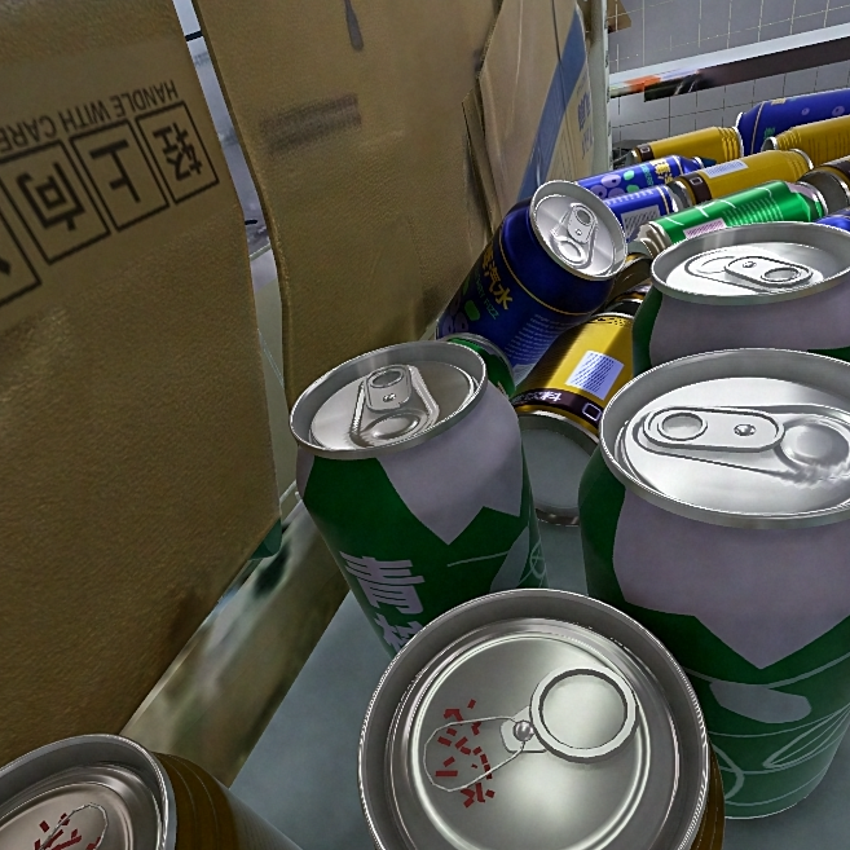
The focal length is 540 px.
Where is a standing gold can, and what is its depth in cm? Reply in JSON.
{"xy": [514, 744], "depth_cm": 9.4}
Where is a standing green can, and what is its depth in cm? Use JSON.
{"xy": [375, 450], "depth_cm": 12.4}
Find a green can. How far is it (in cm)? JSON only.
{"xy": [767, 607], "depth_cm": 9.0}
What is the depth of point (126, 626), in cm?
16.0
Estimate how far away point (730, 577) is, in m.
0.091
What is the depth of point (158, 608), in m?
0.169
